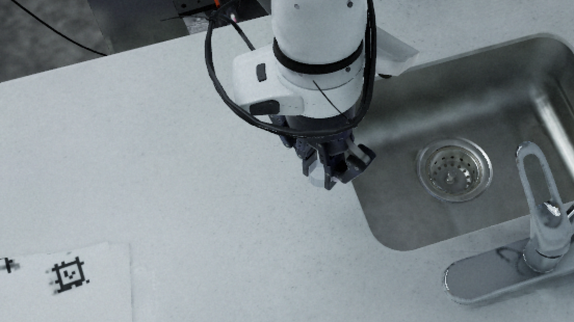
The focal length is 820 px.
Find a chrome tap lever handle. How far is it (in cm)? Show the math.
Pixel: (551, 229)
Edges: (534, 143), (555, 256)
Span in the image = sqrt((555 - 534)**2 + (256 - 143)**2) = 115 px
Physical span ~ 13.5 cm
Distance from the camera = focal length * physical span / span in the image = 820 * 13.5 / 115 = 96.3 cm
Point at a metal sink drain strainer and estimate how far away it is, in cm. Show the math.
Pixel: (454, 179)
Edges: (428, 171), (479, 171)
Span in the image = 479 - 428 = 51 px
Physical span ~ 7.9 cm
Distance from the camera = focal length * physical span / span in the image = 820 * 7.9 / 51 = 127.0 cm
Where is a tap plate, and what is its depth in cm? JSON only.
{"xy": [498, 279], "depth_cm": 100.6}
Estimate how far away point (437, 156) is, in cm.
127.5
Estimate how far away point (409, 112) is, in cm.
128.0
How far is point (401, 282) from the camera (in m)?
1.019
